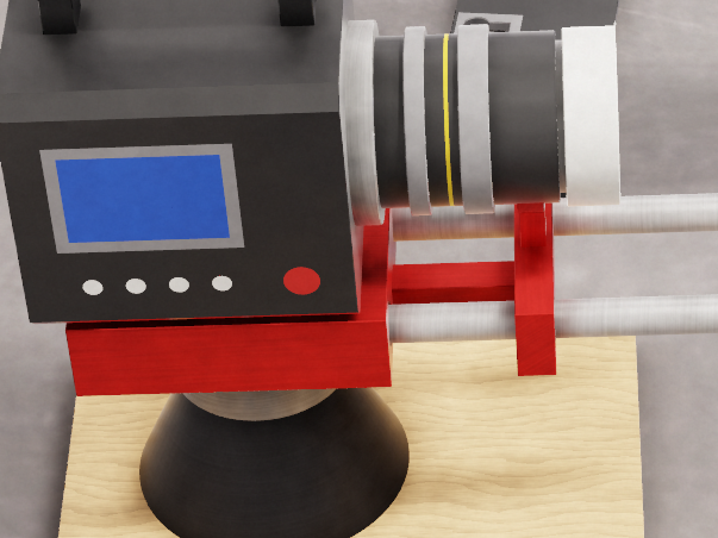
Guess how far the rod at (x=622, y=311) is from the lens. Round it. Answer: Roughly 107 centimetres.
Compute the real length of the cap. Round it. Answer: Roughly 5 centimetres.
